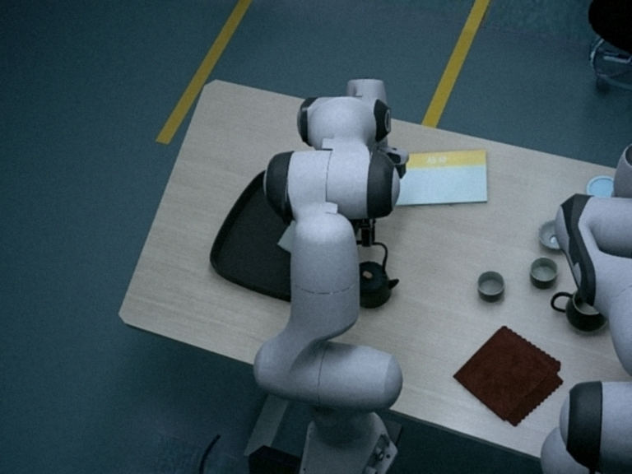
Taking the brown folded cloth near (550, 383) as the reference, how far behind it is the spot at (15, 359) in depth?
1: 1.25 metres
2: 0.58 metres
1: 1.25 metres
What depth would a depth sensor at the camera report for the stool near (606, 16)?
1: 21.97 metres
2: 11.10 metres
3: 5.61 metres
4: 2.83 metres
4: 2.83 metres
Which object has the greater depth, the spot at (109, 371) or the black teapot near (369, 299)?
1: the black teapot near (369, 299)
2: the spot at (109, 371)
2: the spot at (109, 371)
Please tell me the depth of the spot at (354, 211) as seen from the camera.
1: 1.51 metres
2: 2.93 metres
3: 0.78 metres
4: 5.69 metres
1: 1.51 metres
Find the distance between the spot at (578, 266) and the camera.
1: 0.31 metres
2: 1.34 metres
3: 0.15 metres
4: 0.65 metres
2: 1.34 metres
